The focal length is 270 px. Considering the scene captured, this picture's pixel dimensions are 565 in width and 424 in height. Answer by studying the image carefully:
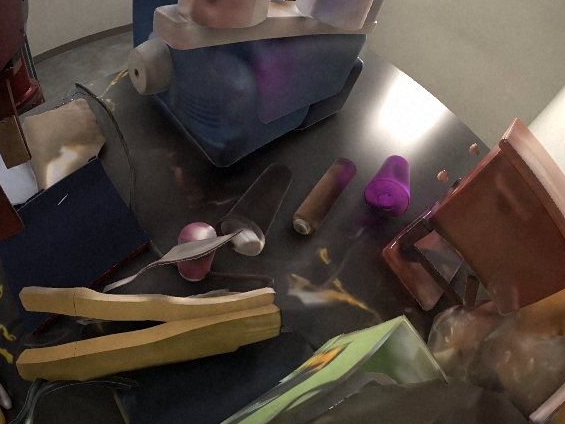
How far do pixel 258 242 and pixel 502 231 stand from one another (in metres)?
0.204

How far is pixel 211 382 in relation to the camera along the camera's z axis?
0.164 metres

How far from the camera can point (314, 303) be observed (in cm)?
24.7

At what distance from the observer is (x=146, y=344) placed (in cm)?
13.4

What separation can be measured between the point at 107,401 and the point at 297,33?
1.100ft

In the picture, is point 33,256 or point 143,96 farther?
point 143,96

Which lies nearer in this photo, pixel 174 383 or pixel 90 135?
pixel 174 383

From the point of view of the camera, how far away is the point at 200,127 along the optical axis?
10.27 inches

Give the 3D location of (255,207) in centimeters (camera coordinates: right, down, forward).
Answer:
(-2.4, -0.4, 23.8)

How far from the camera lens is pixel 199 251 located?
17.0cm

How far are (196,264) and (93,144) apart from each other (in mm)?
213

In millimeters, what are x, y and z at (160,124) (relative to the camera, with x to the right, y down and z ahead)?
(-163, -116, 321)

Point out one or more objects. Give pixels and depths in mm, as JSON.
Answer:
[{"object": "light green box", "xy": [382, 348], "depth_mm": 165}, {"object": "black tapered cylinder", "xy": [250, 215], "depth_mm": 230}, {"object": "reddish-brown box", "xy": [486, 209], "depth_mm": 160}]

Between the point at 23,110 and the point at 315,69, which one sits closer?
the point at 315,69

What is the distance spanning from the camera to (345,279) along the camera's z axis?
0.269 m

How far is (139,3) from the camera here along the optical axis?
0.222 meters

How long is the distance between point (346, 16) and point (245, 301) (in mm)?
219

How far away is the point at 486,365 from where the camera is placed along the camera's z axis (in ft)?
0.440
